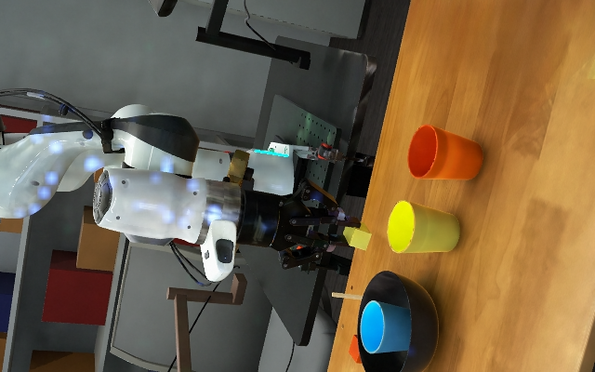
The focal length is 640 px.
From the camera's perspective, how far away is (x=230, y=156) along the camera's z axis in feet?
4.504

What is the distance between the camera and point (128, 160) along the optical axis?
35.01 inches

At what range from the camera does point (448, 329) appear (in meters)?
0.923

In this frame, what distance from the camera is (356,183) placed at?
1.590 meters

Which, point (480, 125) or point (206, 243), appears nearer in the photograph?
point (206, 243)

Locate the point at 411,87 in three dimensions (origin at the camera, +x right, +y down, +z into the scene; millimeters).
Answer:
(199, -172, 1127)

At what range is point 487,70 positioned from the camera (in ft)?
3.026

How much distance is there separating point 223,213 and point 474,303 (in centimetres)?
36.1

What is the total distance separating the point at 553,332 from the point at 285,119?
960 millimetres

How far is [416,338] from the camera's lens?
89.4 cm

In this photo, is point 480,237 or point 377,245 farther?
point 377,245

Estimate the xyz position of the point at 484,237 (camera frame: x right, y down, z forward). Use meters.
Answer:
(0.254, 0.070, 0.874)

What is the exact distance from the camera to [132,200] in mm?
785

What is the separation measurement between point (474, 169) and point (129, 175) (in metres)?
0.466

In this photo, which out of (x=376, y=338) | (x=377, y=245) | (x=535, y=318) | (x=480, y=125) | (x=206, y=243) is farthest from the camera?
(x=377, y=245)

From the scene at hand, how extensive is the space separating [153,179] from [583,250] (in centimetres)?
50.9

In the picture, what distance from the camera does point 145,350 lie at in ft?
7.575
